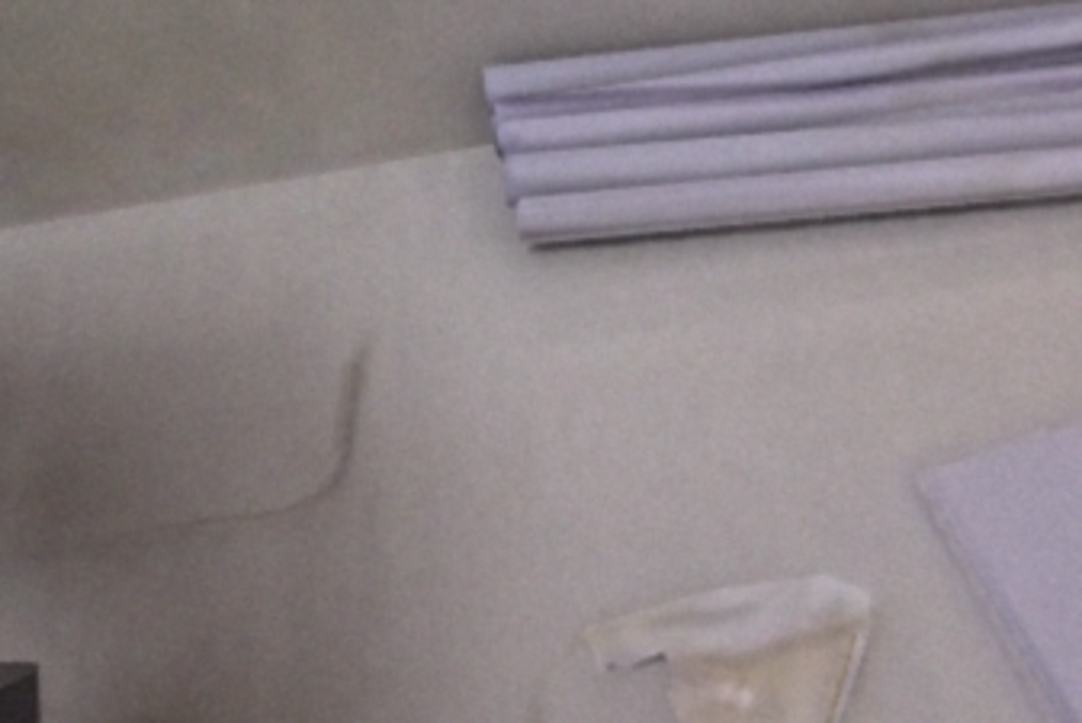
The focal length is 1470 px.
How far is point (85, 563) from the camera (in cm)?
30.4
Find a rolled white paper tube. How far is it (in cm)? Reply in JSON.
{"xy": [772, 187], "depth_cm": 36.0}
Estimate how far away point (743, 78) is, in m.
0.383
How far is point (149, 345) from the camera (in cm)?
35.5
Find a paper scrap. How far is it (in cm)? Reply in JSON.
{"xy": [772, 605], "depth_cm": 27.7}
